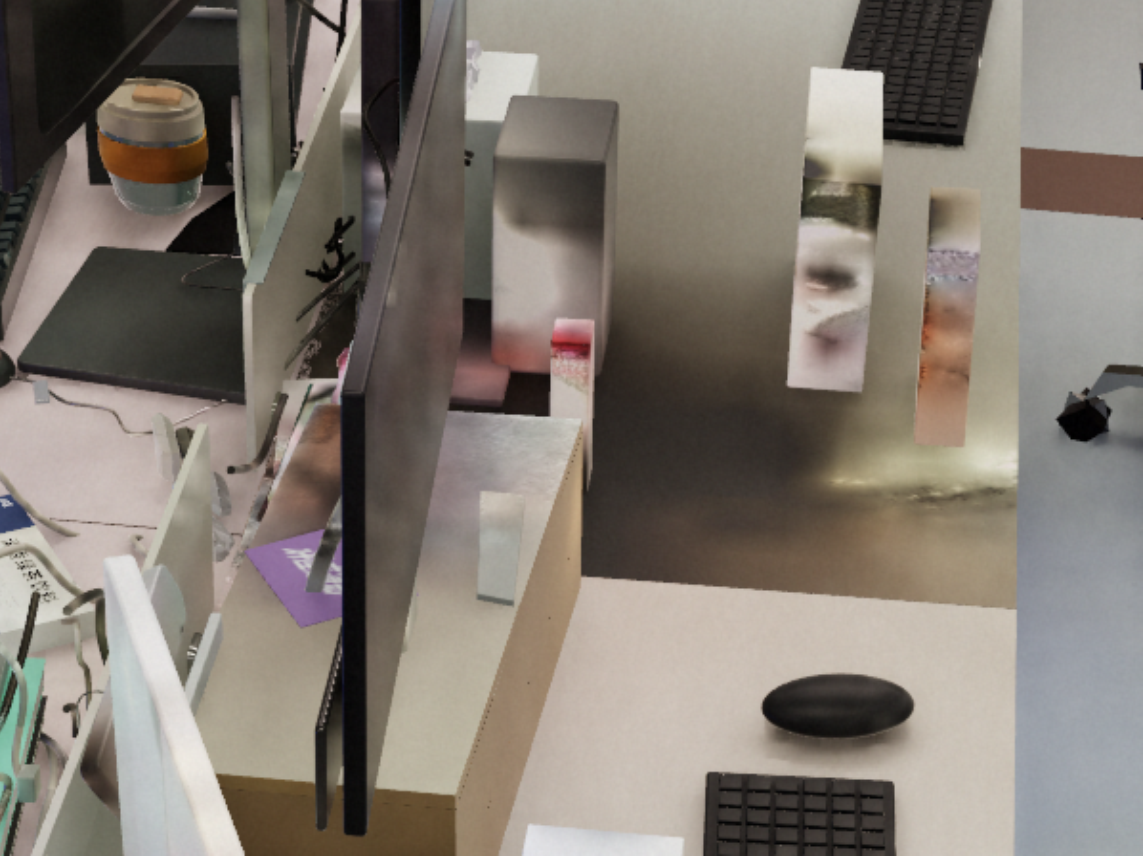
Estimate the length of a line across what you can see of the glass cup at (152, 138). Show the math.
Physical size ≈ 12.3 cm
Edge pixels: (152, 78), (152, 215)
Size in the image = 215 - 78 = 137 px
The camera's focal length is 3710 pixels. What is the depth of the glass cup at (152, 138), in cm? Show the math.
Depth = focal length · physical size / size in the image = 3710 · 12.3 / 137 = 333.1 cm
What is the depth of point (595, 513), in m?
2.855
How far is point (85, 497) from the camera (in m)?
2.879
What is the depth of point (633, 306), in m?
3.144
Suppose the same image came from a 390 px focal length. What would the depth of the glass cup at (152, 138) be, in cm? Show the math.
Depth = focal length · physical size / size in the image = 390 · 12.3 / 137 = 35.0 cm
